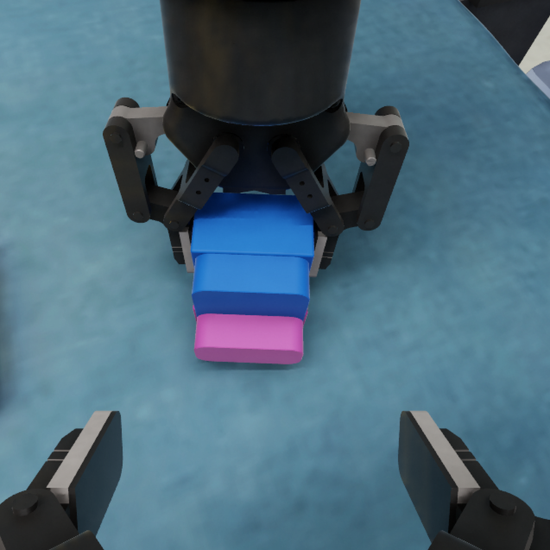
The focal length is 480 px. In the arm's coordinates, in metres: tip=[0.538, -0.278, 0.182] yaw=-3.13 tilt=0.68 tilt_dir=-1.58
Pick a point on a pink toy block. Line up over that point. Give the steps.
Pink toy block: pixel (211, 336)
Spot straight below the gripper: (252, 462)
Error right in the picture ≈ -0.022 m
Error up in the picture ≈ 0.057 m
Picture right, in the arm's axes = (cos(yaw), sin(yaw)) = (cos(-3.13), sin(-3.13)) = (-1.000, -0.012)
Picture up, in the arm's axes = (-sin(yaw), cos(yaw)) = (0.012, -1.000)
Move = error right · picture right + error up · picture up = -0.022 · (-1.000, -0.012) + 0.057 · (0.012, -1.000) = (0.023, -0.057) m
Goal = tip + move = (0.538, -0.278) + (0.023, -0.057) = (0.561, -0.335) m
Length of the move = √(0.023² + (-0.057)²) = 0.061 m
Lined up already (within 0.02 m)? 0.061 ≥ 0.02, so no
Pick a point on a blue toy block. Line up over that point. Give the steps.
Blue toy block: pixel (262, 256)
Spot straight below the gripper: (252, 462)
Error right in the picture ≈ 0.003 m
Error up in the picture ≈ 0.088 m
Picture right, in the arm's axes = (cos(yaw), sin(yaw)) = (cos(-3.13), sin(-3.13)) = (-1.000, -0.012)
Picture up, in the arm's axes = (-sin(yaw), cos(yaw)) = (0.012, -1.000)
Move = error right · picture right + error up · picture up = 0.003 · (-1.000, -0.012) + 0.088 · (0.012, -1.000) = (-0.002, -0.088) m
Goal = tip + move = (0.538, -0.278) + (-0.002, -0.088) = (0.536, -0.366) m
Length of the move = √((-0.002)² + (-0.088)²) = 0.088 m
Lined up already (within 0.02 m)? 0.088 ≥ 0.02, so no
